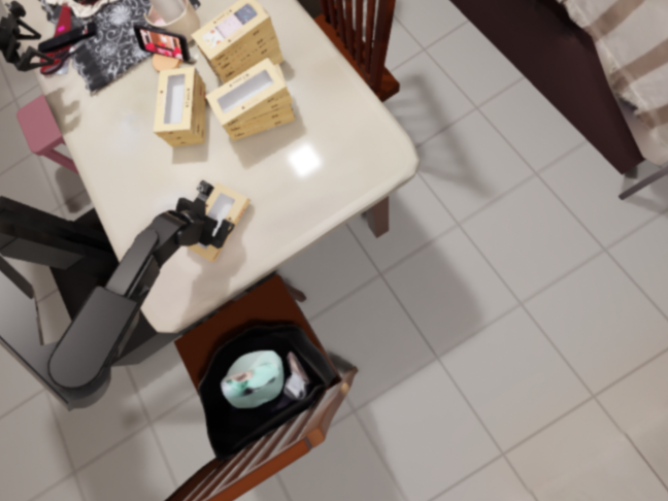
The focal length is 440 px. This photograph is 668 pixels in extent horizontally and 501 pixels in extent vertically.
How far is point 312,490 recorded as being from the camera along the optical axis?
1.695 metres

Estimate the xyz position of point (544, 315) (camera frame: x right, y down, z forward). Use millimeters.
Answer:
(758, 228, 1715)

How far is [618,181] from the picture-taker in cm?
177.2

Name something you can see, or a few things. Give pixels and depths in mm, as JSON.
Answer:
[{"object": "wooden dining chair", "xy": [201, 343], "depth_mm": 1410}, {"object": "mint garment", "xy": [262, 375], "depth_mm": 1155}]

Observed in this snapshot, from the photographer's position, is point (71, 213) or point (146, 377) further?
point (71, 213)

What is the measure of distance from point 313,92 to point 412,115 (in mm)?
885

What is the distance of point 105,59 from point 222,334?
3.023ft

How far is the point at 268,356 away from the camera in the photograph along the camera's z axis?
1177 millimetres

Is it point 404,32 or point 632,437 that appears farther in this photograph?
point 404,32

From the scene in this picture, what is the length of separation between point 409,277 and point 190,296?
964 millimetres

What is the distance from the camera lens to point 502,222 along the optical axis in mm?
1793

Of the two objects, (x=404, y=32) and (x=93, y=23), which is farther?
(x=404, y=32)

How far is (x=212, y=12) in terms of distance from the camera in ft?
4.046

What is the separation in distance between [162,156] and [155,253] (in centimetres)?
42.5

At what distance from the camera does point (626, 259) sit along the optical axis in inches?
67.70

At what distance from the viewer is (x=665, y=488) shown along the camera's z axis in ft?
5.198

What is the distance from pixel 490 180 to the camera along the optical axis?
1.828 m

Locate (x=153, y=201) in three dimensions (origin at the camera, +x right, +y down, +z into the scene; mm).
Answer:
(-486, -133, 1139)
